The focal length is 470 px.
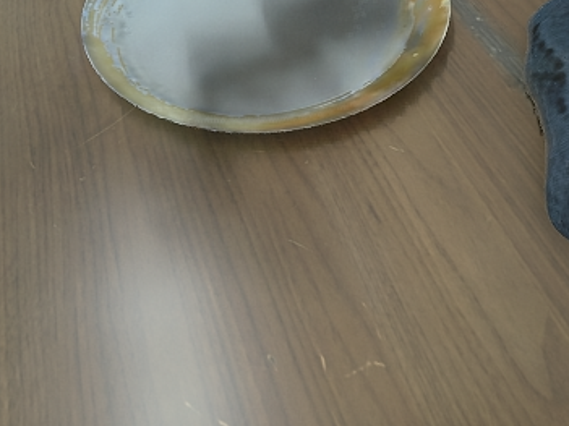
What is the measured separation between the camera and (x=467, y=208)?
267 millimetres

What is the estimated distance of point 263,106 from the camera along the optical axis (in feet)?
1.010

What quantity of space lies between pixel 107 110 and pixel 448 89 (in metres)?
0.226

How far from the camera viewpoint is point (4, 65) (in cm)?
34.2

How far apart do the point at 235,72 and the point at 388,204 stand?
0.143m

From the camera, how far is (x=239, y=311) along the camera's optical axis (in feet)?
0.781

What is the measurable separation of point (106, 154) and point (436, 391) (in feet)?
0.755

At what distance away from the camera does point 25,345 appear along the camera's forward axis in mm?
232

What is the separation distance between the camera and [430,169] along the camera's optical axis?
0.281 meters

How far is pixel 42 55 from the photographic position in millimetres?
346

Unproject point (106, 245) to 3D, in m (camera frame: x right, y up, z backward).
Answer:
(-0.099, -0.018, -0.260)

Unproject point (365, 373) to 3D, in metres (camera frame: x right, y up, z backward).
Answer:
(0.038, -0.075, -0.221)

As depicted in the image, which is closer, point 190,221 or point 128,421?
point 128,421

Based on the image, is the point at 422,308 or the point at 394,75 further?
the point at 394,75

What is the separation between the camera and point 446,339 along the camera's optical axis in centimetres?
22.8

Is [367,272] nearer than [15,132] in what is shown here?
Yes

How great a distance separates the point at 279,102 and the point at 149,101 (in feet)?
0.273

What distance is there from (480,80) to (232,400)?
254 mm

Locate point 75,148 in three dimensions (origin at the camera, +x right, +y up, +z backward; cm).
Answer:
(-13.3, 4.1, -29.8)

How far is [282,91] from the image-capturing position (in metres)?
0.316

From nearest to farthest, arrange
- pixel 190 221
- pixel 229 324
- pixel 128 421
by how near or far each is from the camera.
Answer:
pixel 128 421 < pixel 229 324 < pixel 190 221

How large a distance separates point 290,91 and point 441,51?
4.39 inches

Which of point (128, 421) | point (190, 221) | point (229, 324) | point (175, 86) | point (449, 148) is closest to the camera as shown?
point (128, 421)
